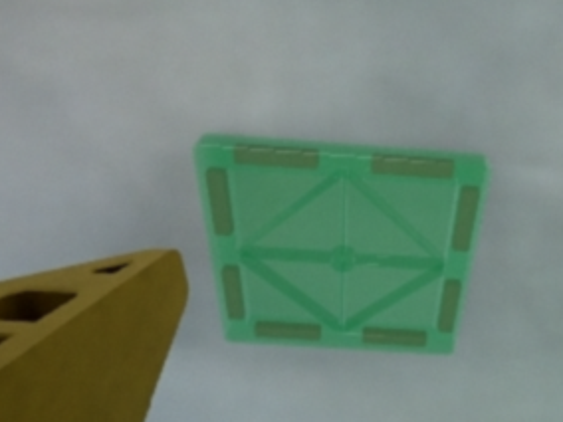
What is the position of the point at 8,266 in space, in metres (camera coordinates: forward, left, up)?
(0.171, 0.077, -0.013)

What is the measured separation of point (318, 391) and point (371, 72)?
12.9 centimetres

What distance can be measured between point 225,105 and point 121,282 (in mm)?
48

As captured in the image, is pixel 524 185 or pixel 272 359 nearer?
pixel 524 185

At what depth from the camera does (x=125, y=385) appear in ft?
0.31

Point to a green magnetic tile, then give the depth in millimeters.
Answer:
(365,252), 126 millimeters

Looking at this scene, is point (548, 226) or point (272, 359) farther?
point (272, 359)

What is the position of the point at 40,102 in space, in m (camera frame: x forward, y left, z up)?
(0.128, 0.056, 0.029)

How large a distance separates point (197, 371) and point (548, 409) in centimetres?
13.3

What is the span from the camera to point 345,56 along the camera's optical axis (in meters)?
0.10

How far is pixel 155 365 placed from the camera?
0.10m

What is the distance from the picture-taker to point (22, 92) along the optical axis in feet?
0.42

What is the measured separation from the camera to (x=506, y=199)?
0.11 meters

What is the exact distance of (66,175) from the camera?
5.57 inches

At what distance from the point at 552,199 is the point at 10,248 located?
0.527 ft

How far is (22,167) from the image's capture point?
143 millimetres

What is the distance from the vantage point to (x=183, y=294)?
110 mm
